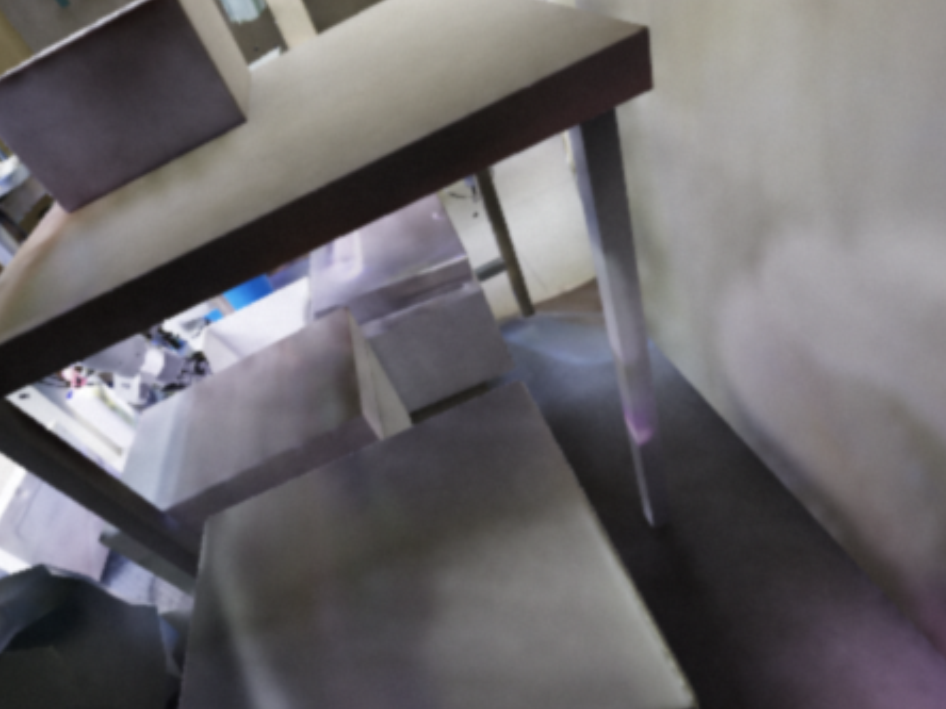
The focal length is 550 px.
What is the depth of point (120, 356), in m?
0.981
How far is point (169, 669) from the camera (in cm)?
67.0
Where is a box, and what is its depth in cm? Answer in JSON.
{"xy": [154, 60], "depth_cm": 71.7}
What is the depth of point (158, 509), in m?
0.758
